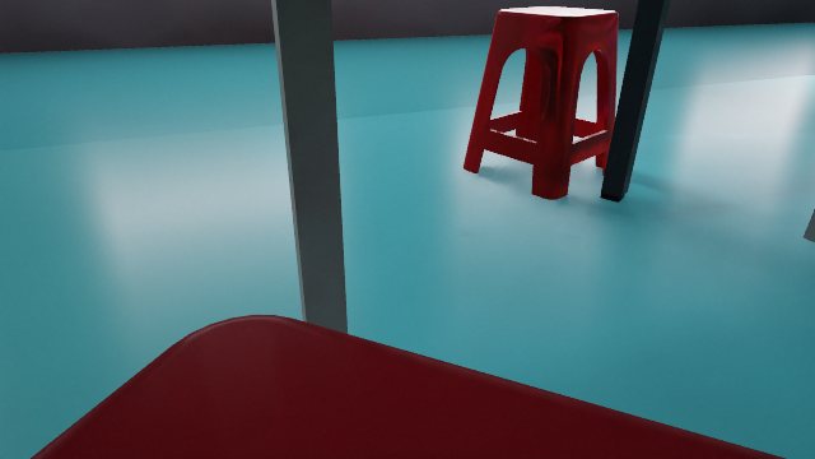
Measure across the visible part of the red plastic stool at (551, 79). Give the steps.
Physical size ≈ 44.3 cm
Edges: (532, 177), (566, 7)
Size in pixels = sqrt((566 - 532)^2 + (177 - 7)^2) = 173 px
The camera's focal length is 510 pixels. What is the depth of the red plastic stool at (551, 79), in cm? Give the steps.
Distance from the camera = focal length * physical size / size in pixels = 510 * 44.3 / 173 = 130.6 cm
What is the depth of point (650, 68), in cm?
123.2
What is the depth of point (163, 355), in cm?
15.7
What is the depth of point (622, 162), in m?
1.347
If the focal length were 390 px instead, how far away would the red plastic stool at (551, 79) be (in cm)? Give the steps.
Distance from the camera = focal length * physical size / size in pixels = 390 * 44.3 / 173 = 99.9 cm
